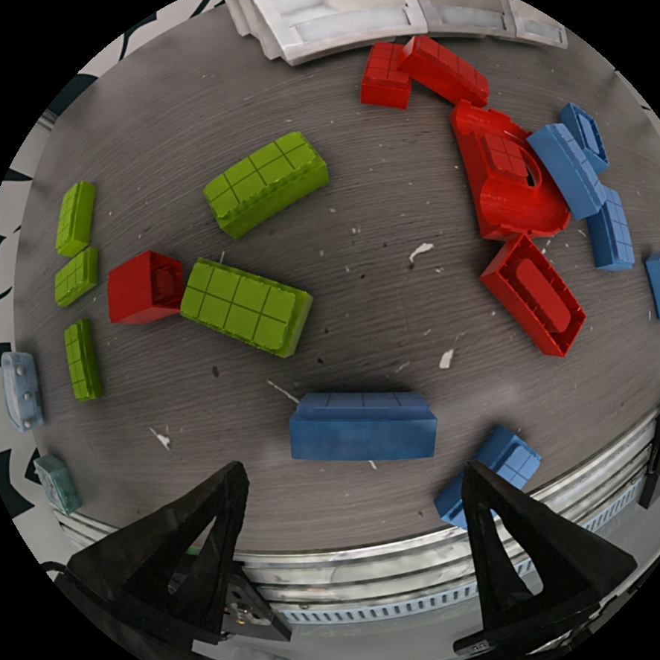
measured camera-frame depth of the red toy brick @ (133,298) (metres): 0.115
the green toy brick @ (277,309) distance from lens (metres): 0.115
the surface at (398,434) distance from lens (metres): 0.102
